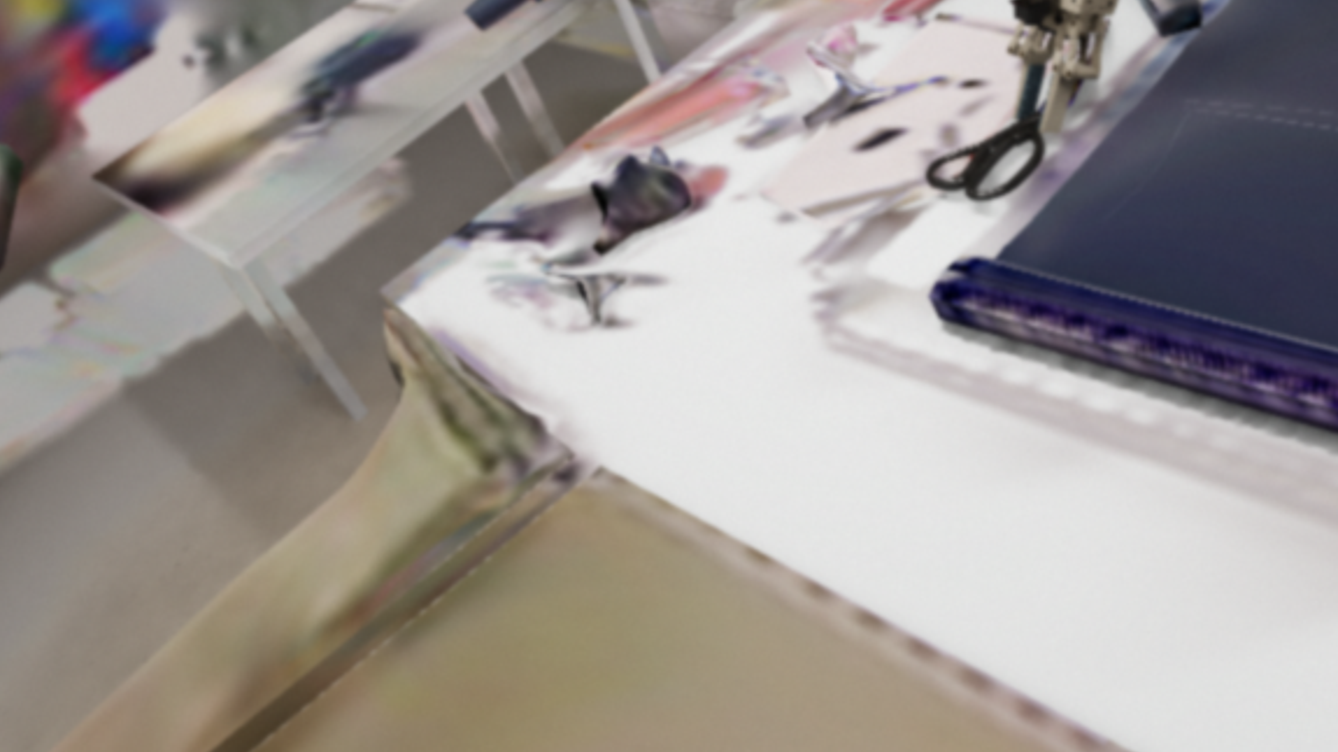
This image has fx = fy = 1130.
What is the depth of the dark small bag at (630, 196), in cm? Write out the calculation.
True size ~ 7.7 cm
Opposite edges: (615, 167), (647, 227)
Apparent size = sqrt((647 - 615)**2 + (227 - 167)**2) = 68 px
Depth = focal length * true size / apparent size = 1130 * 7.7 / 68 = 128.0 cm
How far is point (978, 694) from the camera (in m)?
0.653
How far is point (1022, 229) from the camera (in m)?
0.953
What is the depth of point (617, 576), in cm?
83.8
